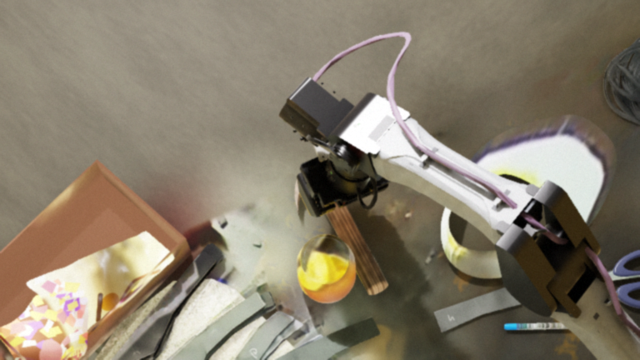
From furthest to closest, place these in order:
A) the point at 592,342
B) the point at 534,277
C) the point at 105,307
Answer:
the point at 105,307, the point at 592,342, the point at 534,277

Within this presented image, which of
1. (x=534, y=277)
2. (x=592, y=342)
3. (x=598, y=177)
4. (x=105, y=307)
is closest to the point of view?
(x=534, y=277)

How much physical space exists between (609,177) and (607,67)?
161 mm

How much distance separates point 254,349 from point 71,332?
0.23 meters

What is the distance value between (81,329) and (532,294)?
57.7 cm

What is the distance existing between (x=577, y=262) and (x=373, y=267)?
1.213ft

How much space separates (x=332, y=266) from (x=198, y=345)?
7.99 inches

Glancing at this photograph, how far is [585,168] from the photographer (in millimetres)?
1666

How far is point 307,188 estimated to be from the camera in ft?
5.10

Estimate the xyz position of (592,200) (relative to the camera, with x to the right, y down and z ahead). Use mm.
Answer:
(364, 27, 1649)

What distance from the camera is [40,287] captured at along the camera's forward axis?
62.13 inches

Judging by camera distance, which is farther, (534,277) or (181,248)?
(181,248)

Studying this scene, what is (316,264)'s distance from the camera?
60.72 inches

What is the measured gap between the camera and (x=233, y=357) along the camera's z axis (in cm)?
158.2

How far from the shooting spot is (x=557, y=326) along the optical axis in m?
1.58

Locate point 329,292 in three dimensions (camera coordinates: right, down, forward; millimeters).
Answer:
(12, 142, 1559)

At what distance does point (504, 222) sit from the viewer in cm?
125.7

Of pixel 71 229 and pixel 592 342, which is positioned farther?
pixel 71 229

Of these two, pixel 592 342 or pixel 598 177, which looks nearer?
pixel 592 342

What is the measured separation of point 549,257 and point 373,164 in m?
0.22

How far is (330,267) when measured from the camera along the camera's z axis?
1.54m

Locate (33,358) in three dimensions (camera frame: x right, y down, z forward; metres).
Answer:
(-0.359, 0.224, 1.548)

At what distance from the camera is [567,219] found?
1272 millimetres
